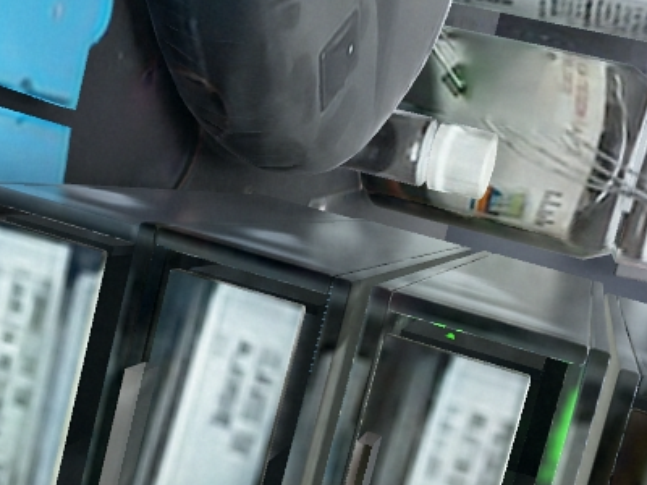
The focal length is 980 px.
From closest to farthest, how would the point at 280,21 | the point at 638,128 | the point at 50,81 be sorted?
the point at 50,81 → the point at 280,21 → the point at 638,128

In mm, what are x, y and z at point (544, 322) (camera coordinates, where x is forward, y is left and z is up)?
(132, -30, -11)

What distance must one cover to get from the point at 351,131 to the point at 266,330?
11.5 centimetres

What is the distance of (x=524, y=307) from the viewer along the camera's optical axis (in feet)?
0.472

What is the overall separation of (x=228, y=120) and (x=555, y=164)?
162 millimetres

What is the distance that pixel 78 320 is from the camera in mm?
140

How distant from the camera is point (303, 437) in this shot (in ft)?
0.430

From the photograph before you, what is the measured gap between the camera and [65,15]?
0.535ft

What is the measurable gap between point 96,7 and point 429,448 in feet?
0.316

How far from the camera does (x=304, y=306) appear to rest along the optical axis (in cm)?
13.8

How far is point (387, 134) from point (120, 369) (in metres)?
0.201

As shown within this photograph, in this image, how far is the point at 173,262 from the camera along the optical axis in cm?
14.0

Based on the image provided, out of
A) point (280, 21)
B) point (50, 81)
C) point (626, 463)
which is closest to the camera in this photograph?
point (626, 463)

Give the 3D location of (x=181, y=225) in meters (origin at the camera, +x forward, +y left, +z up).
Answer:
(0.145, 0.021, 0.002)

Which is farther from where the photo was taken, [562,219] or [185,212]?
[562,219]

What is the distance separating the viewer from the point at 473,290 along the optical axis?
15.0 cm

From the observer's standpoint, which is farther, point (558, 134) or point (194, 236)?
point (558, 134)

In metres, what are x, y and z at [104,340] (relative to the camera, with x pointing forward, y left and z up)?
(0.192, 0.042, -0.019)

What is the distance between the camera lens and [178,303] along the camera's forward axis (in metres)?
0.136

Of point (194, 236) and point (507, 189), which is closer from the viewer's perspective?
point (194, 236)

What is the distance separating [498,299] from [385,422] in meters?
0.030

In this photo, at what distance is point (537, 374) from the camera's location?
13.0 centimetres
